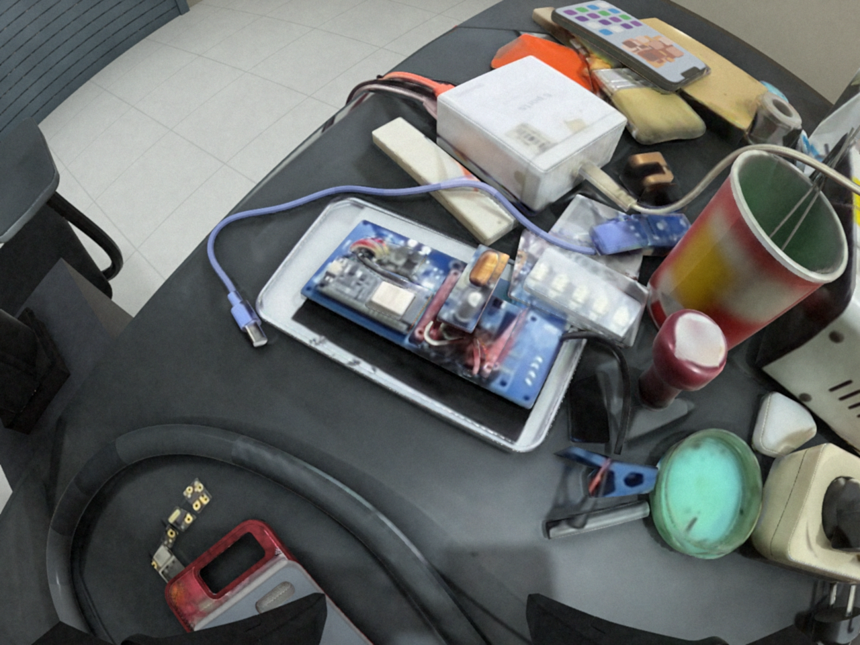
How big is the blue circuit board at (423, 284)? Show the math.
Physical size ≈ 13.3 cm
Endpoints: (340, 243), (558, 352)
Size in the image = sqrt((558 - 340)^2 + (352 - 243)^2) = 244 px
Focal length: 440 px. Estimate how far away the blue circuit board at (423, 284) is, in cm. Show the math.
Distance from the camera = focal length * physical size / size in the image = 440 * 13.3 / 244 = 24.0 cm
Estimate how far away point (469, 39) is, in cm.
35.0
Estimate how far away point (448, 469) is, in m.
0.202
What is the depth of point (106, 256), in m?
1.134
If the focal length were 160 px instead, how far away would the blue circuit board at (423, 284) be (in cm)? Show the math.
Distance from the camera = focal length * physical size / size in the image = 160 * 13.3 / 244 = 8.7 cm
